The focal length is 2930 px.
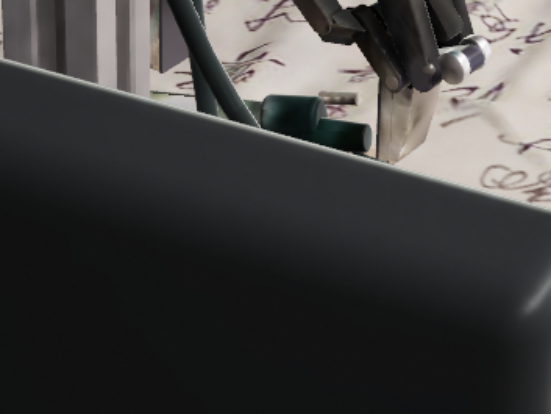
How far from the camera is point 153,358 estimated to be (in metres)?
0.37

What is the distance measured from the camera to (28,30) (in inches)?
30.66

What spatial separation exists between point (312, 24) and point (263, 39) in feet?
0.87

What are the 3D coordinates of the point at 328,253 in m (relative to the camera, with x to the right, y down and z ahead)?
(0.006, 0.006, 0.348)

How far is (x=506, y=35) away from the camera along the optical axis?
1.28 meters

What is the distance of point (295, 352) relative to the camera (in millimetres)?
356

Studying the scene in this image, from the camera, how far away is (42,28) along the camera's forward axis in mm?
785

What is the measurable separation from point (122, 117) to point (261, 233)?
2.9 cm

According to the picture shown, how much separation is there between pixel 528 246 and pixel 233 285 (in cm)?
3.6

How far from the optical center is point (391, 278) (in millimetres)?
345

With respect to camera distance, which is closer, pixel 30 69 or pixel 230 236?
pixel 230 236

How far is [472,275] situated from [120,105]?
56 millimetres

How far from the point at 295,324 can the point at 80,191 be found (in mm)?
32

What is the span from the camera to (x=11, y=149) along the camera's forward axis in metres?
0.36

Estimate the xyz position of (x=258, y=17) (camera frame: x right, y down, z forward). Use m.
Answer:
(-0.008, -0.083, 1.290)

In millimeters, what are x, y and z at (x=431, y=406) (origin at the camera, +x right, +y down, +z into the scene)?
(19, 24, 350)

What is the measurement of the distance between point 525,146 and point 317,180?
851mm

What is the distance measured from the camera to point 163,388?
36.9 centimetres

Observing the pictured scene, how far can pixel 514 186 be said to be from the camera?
1179 mm
